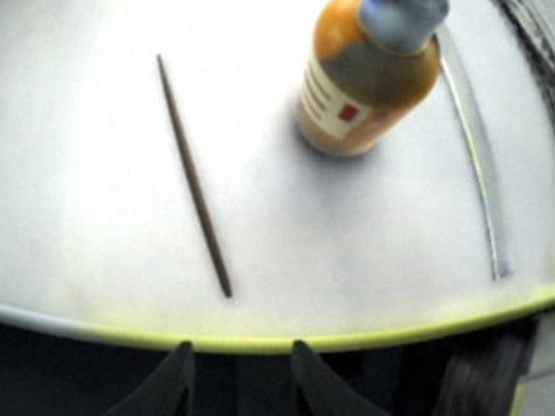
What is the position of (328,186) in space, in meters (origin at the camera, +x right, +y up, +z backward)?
(0.035, 0.015, -0.212)

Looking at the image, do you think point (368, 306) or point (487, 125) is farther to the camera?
point (487, 125)

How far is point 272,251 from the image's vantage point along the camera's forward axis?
0.205m

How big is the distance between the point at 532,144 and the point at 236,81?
29.7 centimetres

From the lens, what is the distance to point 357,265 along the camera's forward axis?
0.690ft

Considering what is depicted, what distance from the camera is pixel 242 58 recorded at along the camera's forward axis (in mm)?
213

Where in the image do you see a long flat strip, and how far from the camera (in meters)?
(454, 75), 0.228 meters

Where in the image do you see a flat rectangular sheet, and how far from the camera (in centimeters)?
(529, 384), 32.0 centimeters

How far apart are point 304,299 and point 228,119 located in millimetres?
137

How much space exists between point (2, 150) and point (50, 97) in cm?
6.8

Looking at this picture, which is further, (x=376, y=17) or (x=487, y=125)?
(x=487, y=125)

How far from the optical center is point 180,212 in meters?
0.201

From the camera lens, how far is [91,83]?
20.1 centimetres

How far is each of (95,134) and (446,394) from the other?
738mm

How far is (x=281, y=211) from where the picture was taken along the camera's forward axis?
0.208 m

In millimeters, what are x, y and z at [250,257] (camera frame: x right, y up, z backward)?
(-18, -34, -204)

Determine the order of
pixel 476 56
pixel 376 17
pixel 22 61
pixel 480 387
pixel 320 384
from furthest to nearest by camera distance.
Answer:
pixel 480 387 > pixel 476 56 > pixel 22 61 > pixel 376 17 > pixel 320 384

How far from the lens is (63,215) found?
192 mm

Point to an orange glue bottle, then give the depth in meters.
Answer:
[331,109], 0.149 meters

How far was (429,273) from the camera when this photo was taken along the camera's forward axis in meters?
0.215
